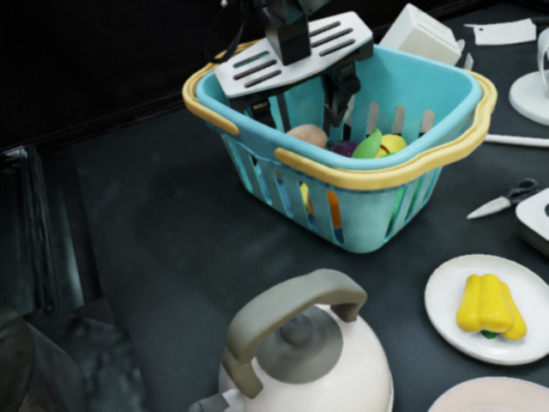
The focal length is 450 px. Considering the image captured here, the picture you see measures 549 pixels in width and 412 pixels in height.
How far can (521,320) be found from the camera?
33.6 centimetres

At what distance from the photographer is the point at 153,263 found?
1.464 feet

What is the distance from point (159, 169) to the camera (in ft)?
1.849

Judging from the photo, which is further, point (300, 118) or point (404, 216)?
point (300, 118)

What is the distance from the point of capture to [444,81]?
412mm

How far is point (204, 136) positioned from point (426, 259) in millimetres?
338

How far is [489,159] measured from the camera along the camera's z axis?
1.660ft

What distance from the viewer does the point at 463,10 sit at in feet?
2.664

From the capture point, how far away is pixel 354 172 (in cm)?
31.8

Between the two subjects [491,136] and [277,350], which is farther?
[491,136]

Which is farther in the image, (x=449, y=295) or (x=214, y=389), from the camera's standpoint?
(x=449, y=295)

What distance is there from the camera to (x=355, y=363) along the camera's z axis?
0.908 feet

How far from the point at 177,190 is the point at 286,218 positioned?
0.468 feet

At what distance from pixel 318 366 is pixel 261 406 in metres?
0.042

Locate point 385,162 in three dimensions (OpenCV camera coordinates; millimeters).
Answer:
(78, -30, 315)

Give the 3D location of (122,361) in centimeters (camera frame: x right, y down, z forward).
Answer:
(-11.2, 11.4, 32.9)

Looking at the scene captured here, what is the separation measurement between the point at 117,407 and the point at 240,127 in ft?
0.756
